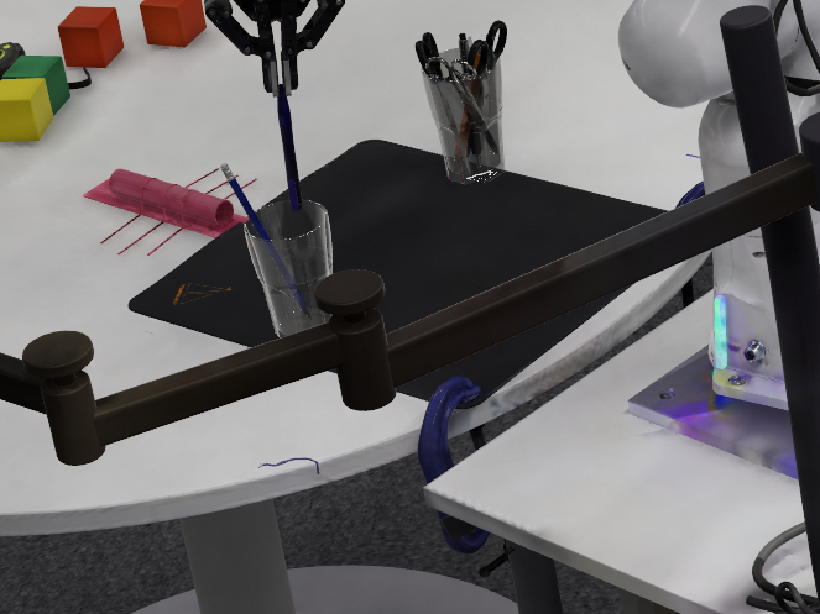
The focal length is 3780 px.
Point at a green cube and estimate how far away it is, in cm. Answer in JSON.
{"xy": [30, 66], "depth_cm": 400.7}
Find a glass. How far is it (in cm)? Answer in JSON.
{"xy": [468, 101], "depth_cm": 366.4}
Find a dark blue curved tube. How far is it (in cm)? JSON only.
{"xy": [434, 439], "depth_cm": 331.9}
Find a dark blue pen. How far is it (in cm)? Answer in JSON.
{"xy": [288, 131], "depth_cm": 339.0}
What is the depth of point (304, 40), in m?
3.340
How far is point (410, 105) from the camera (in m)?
3.899
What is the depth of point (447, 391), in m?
3.333
